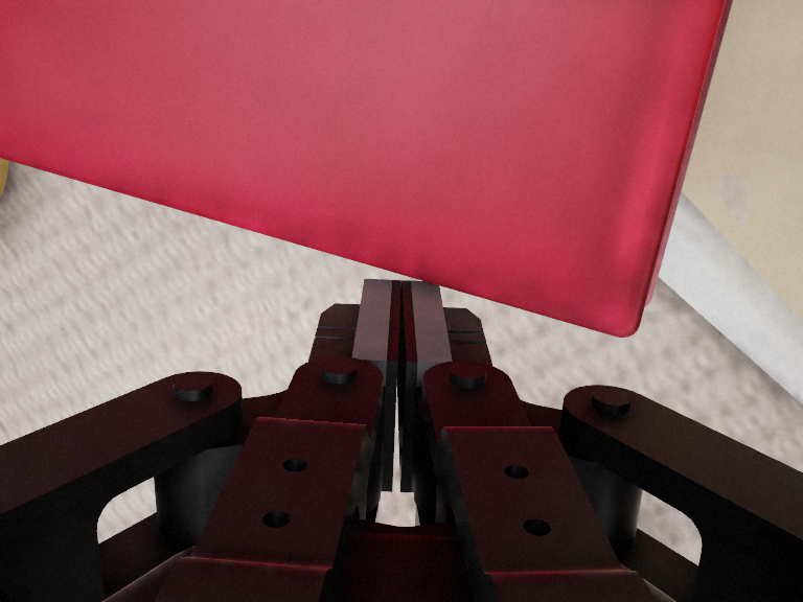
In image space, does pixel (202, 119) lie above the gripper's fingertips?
Yes
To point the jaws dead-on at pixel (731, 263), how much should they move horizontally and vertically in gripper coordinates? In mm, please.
right 91 / down 13
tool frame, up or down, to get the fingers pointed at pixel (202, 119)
up
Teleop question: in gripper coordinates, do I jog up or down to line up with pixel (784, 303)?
down
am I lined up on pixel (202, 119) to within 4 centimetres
No
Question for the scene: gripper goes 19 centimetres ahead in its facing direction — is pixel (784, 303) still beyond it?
No
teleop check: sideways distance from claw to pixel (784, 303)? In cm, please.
right 10.5
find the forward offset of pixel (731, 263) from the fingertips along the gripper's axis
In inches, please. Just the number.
3.2
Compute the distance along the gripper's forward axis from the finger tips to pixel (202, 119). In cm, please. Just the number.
1.8
